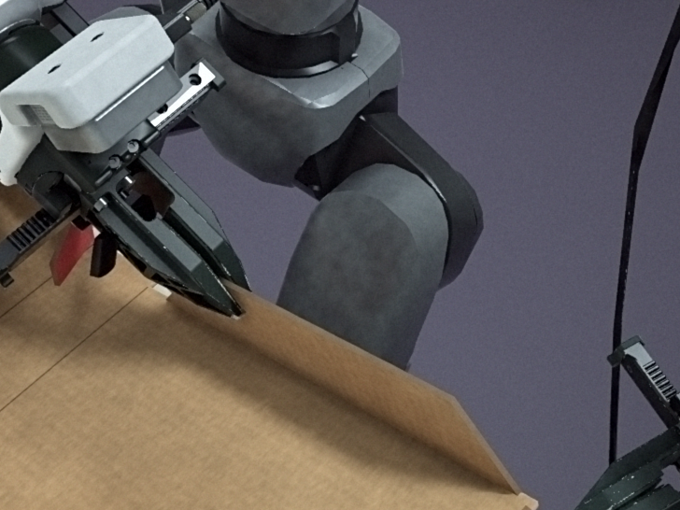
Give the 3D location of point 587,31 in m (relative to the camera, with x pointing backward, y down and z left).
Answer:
(-1.751, -0.386, -0.428)

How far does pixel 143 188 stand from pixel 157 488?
0.124m

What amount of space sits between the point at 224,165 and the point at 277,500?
3.818ft

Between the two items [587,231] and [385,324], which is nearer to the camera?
[385,324]

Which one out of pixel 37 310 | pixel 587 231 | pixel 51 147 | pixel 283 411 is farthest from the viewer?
pixel 587 231

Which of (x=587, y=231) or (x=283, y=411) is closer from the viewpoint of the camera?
(x=283, y=411)

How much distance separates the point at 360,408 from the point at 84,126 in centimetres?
15.7

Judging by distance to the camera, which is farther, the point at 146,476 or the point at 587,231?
the point at 587,231

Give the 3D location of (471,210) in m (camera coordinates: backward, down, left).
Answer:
(-0.684, -0.030, -0.088)

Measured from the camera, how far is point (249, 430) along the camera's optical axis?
16.63 inches

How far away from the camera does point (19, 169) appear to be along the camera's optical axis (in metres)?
0.415

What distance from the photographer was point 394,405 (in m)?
0.392

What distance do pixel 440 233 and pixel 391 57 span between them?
120 mm

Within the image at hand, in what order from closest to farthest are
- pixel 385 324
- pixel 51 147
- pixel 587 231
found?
pixel 51 147
pixel 385 324
pixel 587 231

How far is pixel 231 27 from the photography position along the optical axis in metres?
0.634

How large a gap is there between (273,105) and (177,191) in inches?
8.76

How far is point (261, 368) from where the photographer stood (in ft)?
1.464

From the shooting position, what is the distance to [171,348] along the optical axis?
46.7cm

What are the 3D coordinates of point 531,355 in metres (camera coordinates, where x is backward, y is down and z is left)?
(-1.390, 0.137, -0.262)

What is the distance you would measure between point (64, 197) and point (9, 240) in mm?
29

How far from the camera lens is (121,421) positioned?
17.36 inches

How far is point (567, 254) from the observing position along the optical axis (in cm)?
148.8

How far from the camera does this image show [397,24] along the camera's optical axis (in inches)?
67.71
